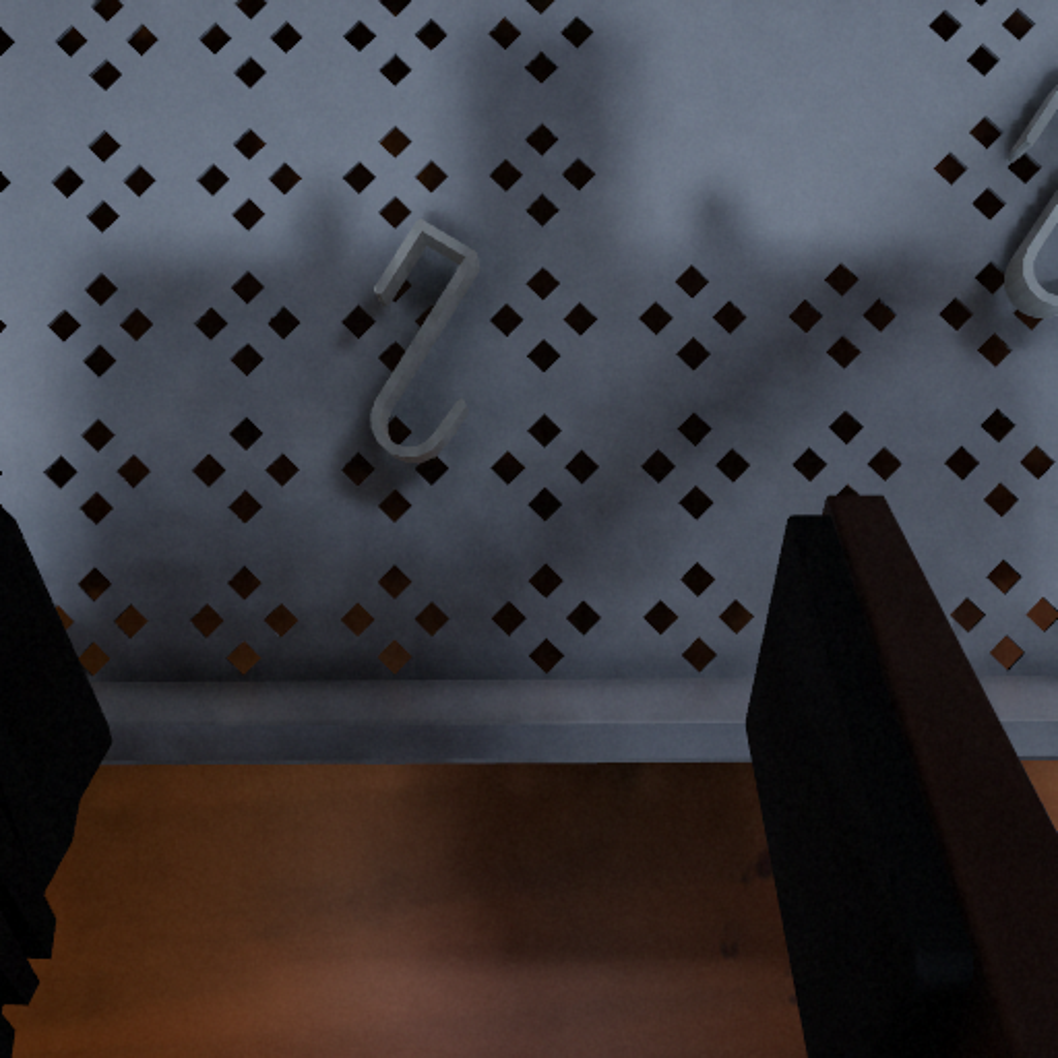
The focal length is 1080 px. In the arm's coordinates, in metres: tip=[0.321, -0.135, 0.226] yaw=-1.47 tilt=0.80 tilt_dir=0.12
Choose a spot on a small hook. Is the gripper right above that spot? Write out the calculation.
Small hook: at (379, 414)
Where the gripper would land: (502, 615)
Gap right in the picture ~ -0.020 m
Gap up in the picture ~ 0.036 m
Picture right, in the arm's axes = (cos(yaw), sin(yaw)) = (cos(-1.47), sin(-1.47)) = (0.101, -0.995)
Picture up, in the arm's axes = (-sin(yaw), cos(yaw)) = (0.995, 0.101)
Move = gap right * picture right + gap up * picture up = -0.020 * (0.101, -0.995) + 0.036 * (0.995, 0.101) = (0.034, 0.024) m
New position = tip + move = (0.321, -0.135) + (0.034, 0.024) = (0.355, -0.111) m
Length of the move = sqrt(0.034**2 + 0.024**2) = 0.042 m
Lined up (within 0.02 m)? 0.042 >= 0.02, so no
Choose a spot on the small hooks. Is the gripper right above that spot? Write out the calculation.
Small hooks: at (1023, 259)
Where the gripper would land: (502, 615)
Gap right in the picture ~ 0.094 m
Gap up in the picture ~ 0.064 m
Picture right, in the arm's axes = (cos(yaw), sin(yaw)) = (cos(-1.47), sin(-1.47)) = (0.101, -0.995)
Picture up, in the arm's axes = (-sin(yaw), cos(yaw)) = (0.995, 0.101)
Move = gap right * picture right + gap up * picture up = 0.094 * (0.101, -0.995) + 0.064 * (0.995, 0.101) = (0.073, -0.087) m
New position = tip + move = (0.321, -0.135) + (0.073, -0.087) = (0.394, -0.222) m
Length of the move = sqrt(0.073**2 + (-0.087)**2) = 0.114 m
Lined up (within 0.02 m)? 0.114 >= 0.02, so no
